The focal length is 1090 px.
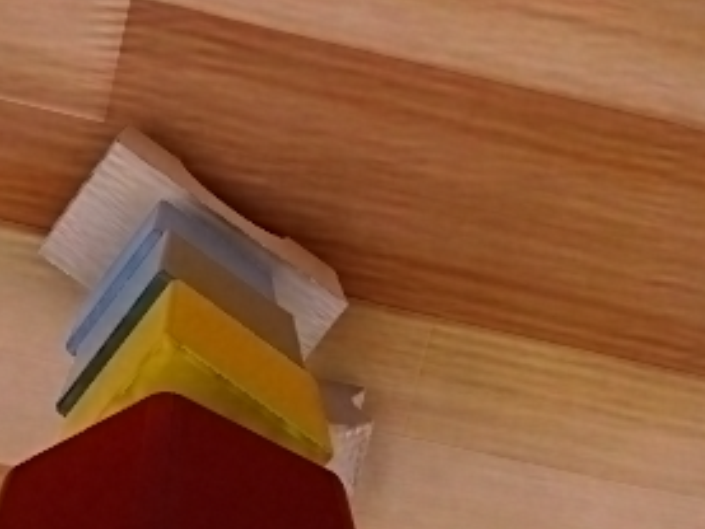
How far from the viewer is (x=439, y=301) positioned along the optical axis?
27.0 centimetres

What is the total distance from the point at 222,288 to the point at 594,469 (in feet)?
0.455

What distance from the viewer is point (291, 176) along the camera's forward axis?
257mm

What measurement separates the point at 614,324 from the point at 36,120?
14.8cm

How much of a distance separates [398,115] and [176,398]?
0.151 meters

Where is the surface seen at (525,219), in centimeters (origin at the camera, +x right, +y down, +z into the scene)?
(4.1, -1.1, 26.7)

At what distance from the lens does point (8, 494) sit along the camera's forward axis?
11.1 centimetres

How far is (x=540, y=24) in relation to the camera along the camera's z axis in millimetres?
255

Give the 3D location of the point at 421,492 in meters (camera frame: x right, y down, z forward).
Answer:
(0.017, 0.057, 0.282)

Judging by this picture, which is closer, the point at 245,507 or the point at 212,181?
the point at 245,507

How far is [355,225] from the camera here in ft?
0.860

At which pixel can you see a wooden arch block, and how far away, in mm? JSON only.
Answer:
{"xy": [72, 242], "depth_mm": 225}

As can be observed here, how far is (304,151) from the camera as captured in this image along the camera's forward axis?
0.256 meters

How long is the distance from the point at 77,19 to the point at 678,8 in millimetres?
139

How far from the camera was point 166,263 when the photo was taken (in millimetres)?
174

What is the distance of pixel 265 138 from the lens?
0.254m

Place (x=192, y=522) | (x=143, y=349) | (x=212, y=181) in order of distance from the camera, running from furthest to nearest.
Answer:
1. (x=212, y=181)
2. (x=143, y=349)
3. (x=192, y=522)

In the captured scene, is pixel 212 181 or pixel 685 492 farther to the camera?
pixel 685 492
